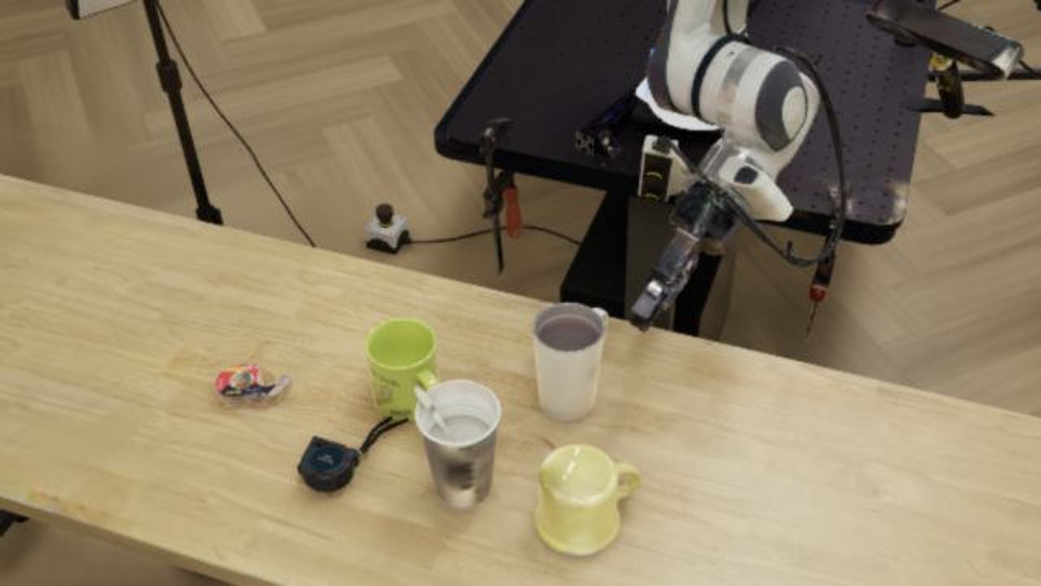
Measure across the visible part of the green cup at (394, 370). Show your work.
Actual span ≈ 8.2 cm
Endpoints: (369, 375), (437, 364)
Span in pixels = √((437 − 369)² + (375 − 364)²) = 69 px
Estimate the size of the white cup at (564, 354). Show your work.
Actual span ≈ 14.4 cm
Endpoints: (554, 417), (573, 302)
Span in pixels = √((573 − 554)² + (417 − 302)²) = 117 px
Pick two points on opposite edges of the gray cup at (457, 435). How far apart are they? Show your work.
Actual span ≈ 14.9 cm
Endpoints: (457, 380), (457, 509)
Span in pixels = 509 − 380 = 129 px
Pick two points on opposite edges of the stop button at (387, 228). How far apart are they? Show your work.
Actual span ≈ 10.2 cm
Endpoints: (369, 224), (409, 234)
Span in pixels = √((409 − 369)² + (234 − 224)²) = 41 px
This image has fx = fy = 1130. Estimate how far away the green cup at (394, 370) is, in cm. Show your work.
Distance from the camera = focal length × actual span ÷ span in pixels = 1130 × 8.2 ÷ 69 = 134.3 cm
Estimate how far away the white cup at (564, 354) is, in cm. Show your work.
Distance from the camera = focal length × actual span ÷ span in pixels = 1130 × 14.4 ÷ 117 = 139.1 cm
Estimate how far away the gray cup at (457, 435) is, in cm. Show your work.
Distance from the camera = focal length × actual span ÷ span in pixels = 1130 × 14.9 ÷ 129 = 130.5 cm
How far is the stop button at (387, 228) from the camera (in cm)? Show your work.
Distance from the camera = focal length × actual span ÷ span in pixels = 1130 × 10.2 ÷ 41 = 281.1 cm
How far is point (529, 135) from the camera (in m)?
1.68
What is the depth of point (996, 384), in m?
2.32
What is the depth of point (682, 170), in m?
1.31
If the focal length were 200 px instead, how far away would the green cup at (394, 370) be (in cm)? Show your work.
Distance from the camera = focal length × actual span ÷ span in pixels = 200 × 8.2 ÷ 69 = 23.8 cm
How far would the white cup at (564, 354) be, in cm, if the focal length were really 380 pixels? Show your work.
Distance from the camera = focal length × actual span ÷ span in pixels = 380 × 14.4 ÷ 117 = 46.8 cm
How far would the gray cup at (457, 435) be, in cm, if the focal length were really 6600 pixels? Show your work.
Distance from the camera = focal length × actual span ÷ span in pixels = 6600 × 14.9 ÷ 129 = 762.3 cm
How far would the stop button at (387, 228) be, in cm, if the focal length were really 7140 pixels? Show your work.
Distance from the camera = focal length × actual span ÷ span in pixels = 7140 × 10.2 ÷ 41 = 1776.3 cm
